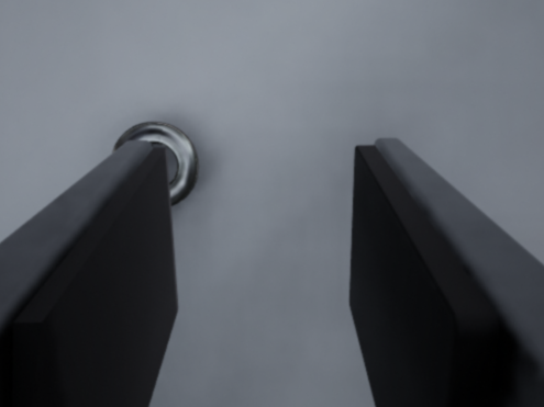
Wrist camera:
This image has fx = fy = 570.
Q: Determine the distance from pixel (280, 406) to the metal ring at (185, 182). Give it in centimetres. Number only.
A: 6.1
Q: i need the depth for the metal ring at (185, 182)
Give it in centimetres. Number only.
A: 12.7
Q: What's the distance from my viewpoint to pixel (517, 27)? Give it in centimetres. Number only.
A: 12.9
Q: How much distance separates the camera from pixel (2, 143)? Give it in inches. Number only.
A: 5.2
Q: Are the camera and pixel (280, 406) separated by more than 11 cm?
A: yes
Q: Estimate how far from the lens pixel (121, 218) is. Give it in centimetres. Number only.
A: 6.1
